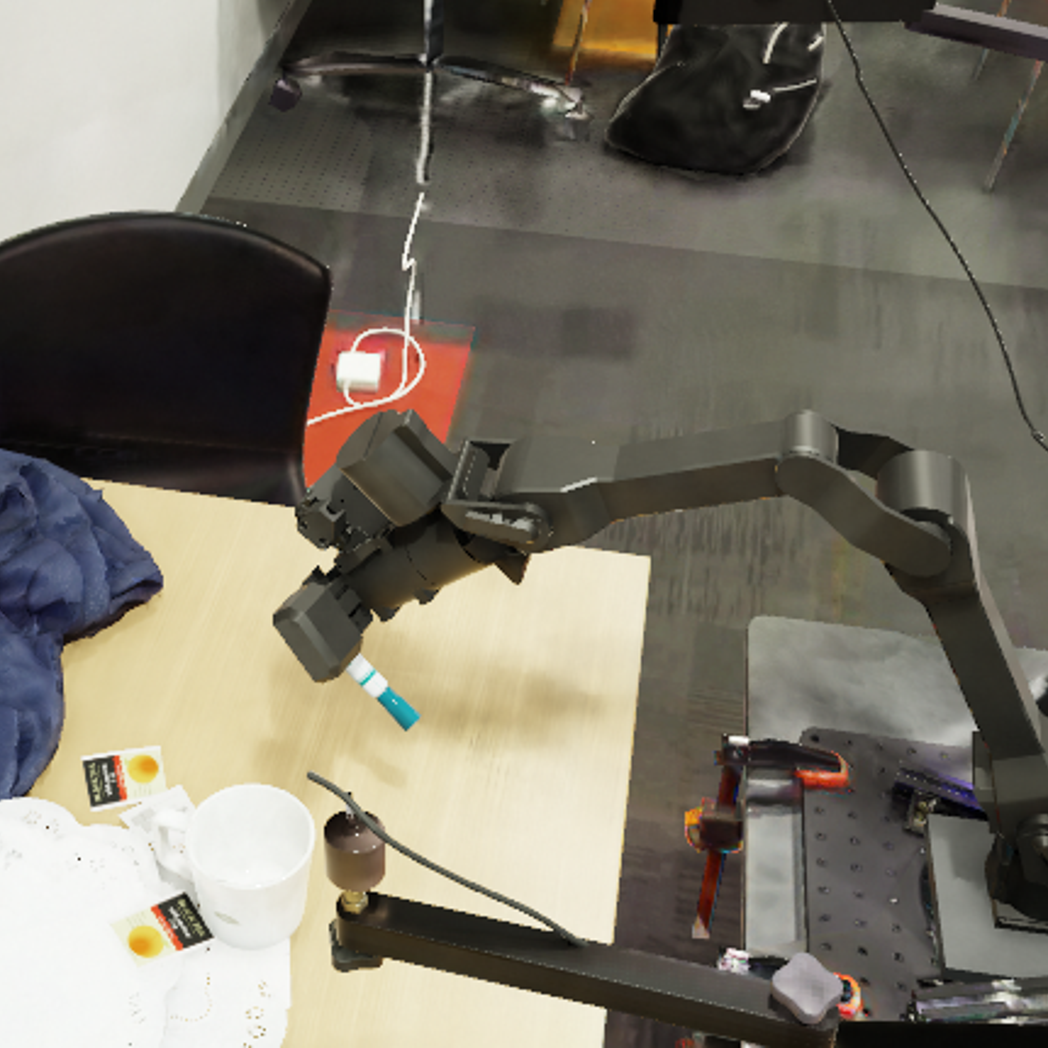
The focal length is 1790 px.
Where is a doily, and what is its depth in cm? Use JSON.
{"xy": [3, 944], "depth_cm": 133.0}
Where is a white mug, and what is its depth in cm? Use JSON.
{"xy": [269, 885], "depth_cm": 127.5}
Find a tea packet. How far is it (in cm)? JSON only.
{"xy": [159, 934], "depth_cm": 133.2}
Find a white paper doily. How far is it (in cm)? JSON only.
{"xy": [242, 980], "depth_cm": 131.1}
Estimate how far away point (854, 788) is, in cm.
143.0
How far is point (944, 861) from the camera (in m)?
1.348
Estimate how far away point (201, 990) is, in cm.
130.5
